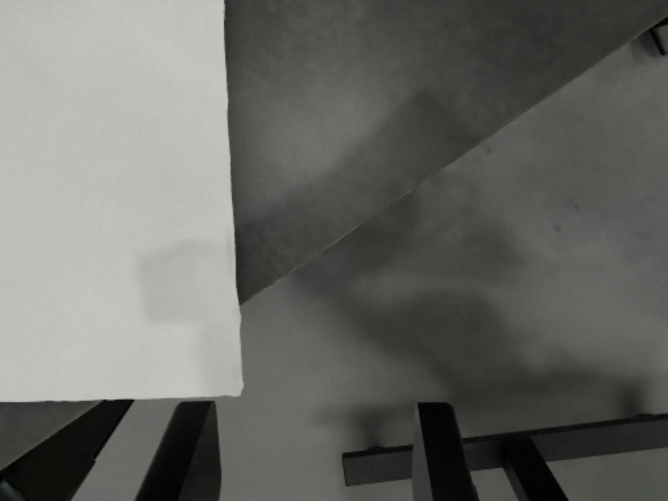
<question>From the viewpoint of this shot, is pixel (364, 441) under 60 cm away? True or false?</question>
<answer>False</answer>
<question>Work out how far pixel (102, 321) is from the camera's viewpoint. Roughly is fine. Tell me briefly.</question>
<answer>Depth: 27 cm.</answer>
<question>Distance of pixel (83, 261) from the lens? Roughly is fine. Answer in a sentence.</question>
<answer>It's 26 cm away.</answer>
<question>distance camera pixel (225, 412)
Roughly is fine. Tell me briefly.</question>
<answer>Maybe 119 cm.</answer>
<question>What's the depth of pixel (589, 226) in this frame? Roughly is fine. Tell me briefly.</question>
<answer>Roughly 112 cm.</answer>
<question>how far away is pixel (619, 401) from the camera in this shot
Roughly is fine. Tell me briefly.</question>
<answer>119 cm from the camera.</answer>
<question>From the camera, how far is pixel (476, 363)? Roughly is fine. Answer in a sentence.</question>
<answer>Pixel (476, 363) sits about 118 cm away.</answer>
